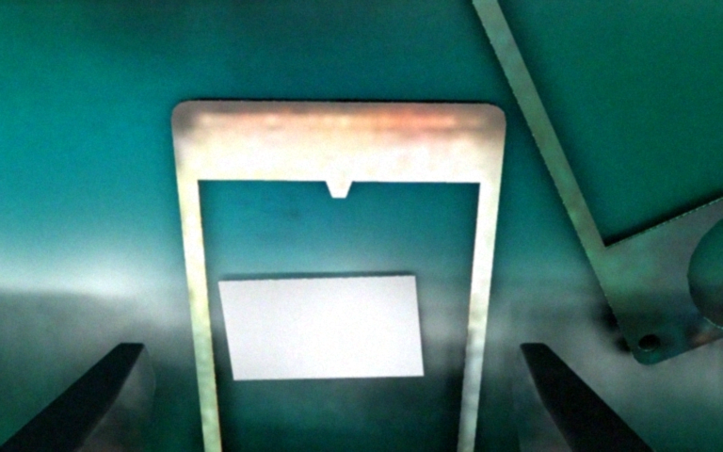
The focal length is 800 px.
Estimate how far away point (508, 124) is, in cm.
12.1
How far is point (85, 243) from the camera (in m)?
0.13
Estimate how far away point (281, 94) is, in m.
0.12
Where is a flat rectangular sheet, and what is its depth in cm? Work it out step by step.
Pixel: (361, 329)
Edges: (226, 330), (419, 325)
Apparent size = sqrt((419 - 226)^2 + (330 - 325)^2) = 193 px
Actual size: about 3.3 cm
Depth = focal length * actual size / apparent size = 800 * 3.3 / 193 = 13.7 cm
